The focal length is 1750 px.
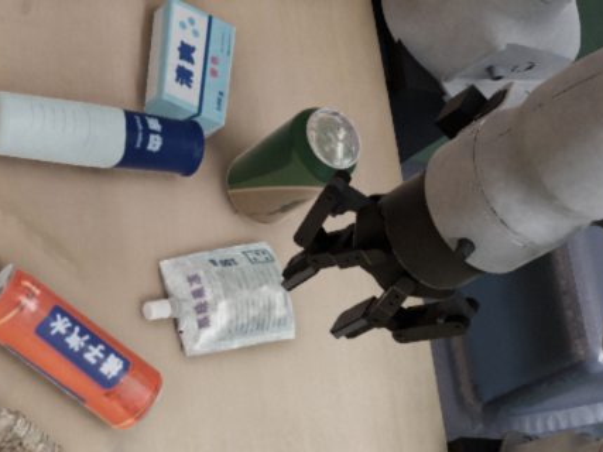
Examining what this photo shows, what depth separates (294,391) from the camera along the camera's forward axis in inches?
55.91

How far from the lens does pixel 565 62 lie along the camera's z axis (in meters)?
1.671

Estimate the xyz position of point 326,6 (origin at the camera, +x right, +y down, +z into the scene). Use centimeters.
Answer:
(2.3, -20.1, 160.4)

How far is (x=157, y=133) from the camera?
137.4 centimetres

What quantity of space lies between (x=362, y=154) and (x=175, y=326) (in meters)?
0.280

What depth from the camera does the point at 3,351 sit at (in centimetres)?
127.9

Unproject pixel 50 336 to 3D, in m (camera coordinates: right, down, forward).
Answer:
(-0.179, 0.079, 1.249)

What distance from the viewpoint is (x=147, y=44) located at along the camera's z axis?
4.804ft

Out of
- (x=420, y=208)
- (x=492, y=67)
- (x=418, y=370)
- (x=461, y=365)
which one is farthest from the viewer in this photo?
(x=461, y=365)

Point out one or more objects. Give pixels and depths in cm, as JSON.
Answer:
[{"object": "orange red drink can", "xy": [50, 338], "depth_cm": 125.0}, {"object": "silvery drink pouch", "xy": [226, 310], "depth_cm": 138.3}, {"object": "light blue soap box", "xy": [180, 75], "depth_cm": 143.3}, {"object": "green drink can", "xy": [261, 189], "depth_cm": 141.8}]

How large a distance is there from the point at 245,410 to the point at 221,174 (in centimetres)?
20.4

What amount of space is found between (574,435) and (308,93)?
1.242 feet

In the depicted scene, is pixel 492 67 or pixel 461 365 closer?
pixel 492 67

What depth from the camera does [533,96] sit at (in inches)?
39.20

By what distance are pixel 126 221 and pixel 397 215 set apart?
364 mm

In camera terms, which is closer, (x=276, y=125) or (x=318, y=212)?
(x=318, y=212)

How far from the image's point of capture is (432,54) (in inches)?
63.35

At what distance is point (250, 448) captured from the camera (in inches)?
54.12
